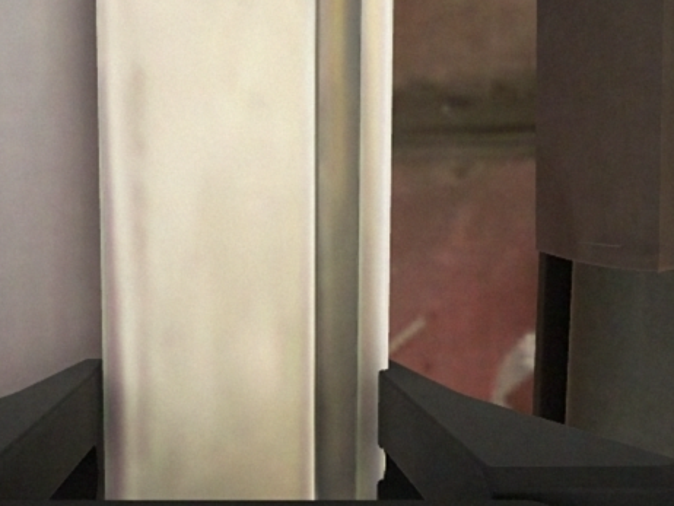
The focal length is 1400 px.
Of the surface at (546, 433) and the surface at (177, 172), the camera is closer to the surface at (546, 433).
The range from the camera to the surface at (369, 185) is 7 inches.
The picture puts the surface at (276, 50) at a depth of 7 inches.
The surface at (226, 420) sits 7 inches from the camera.
